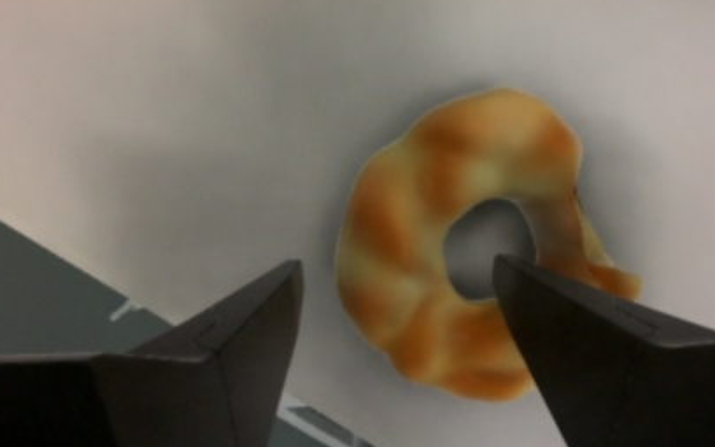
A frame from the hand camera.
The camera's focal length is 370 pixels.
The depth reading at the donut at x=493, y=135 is 103 mm.
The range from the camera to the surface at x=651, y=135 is 126 mm.
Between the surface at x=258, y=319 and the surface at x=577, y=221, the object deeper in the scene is the surface at x=577, y=221.
